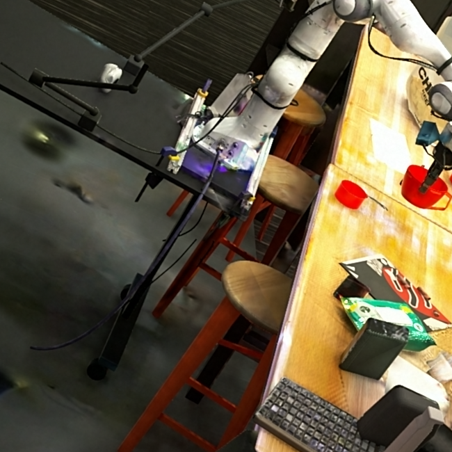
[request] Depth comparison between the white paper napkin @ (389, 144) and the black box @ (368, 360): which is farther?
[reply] the white paper napkin
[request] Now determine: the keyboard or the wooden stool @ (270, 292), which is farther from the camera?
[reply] the wooden stool
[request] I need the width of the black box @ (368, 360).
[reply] 0.4 ft
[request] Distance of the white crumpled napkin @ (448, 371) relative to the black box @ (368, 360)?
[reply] 1.1 ft
